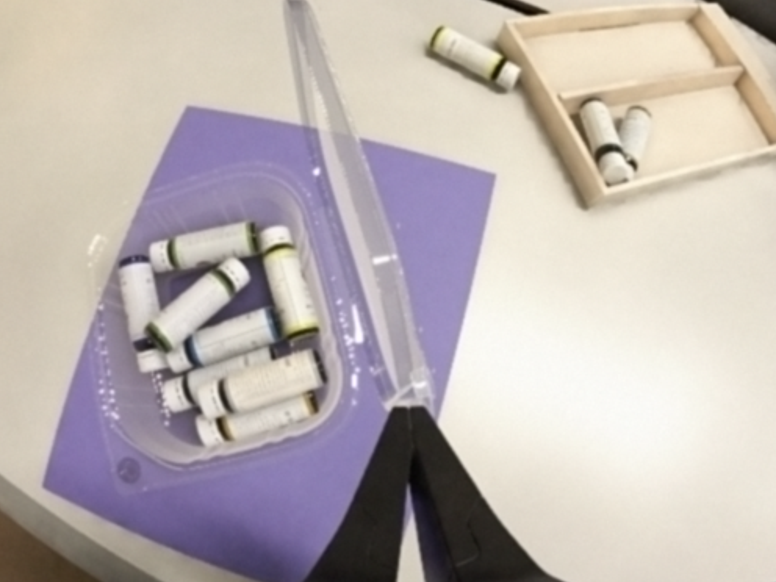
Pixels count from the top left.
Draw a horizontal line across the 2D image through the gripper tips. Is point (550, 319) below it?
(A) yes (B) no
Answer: (B) no
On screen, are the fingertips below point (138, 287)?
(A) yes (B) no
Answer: (A) yes
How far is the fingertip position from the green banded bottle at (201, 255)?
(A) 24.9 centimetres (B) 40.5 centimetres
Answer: (A) 24.9 centimetres
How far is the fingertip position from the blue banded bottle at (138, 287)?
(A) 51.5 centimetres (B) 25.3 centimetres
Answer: (B) 25.3 centimetres
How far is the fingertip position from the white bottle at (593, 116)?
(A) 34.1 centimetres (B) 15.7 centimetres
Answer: (A) 34.1 centimetres
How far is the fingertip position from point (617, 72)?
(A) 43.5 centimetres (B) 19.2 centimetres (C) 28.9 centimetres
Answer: (A) 43.5 centimetres
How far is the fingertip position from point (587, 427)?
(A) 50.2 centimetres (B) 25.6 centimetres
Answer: (B) 25.6 centimetres
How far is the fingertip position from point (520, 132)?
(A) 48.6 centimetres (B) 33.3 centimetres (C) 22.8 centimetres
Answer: (B) 33.3 centimetres
